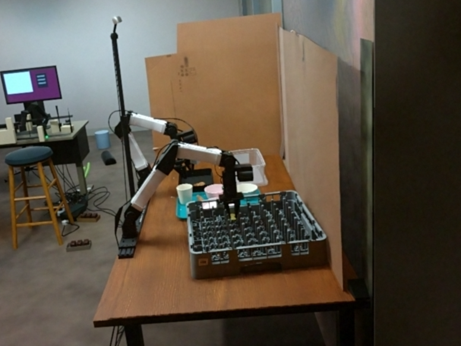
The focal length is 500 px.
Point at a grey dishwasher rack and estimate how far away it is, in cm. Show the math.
Location: (228, 266)
Edges: (188, 241), (319, 226)
Size in pixels = √((319 - 188)² + (241 - 226)²) = 132 px
Real size ≈ 50.2 cm
Distance = focal length · real size / size in pixels = 500 · 50.2 / 132 = 190.2 cm
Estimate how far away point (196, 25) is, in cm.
291.7
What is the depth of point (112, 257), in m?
3.654
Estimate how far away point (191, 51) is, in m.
2.958
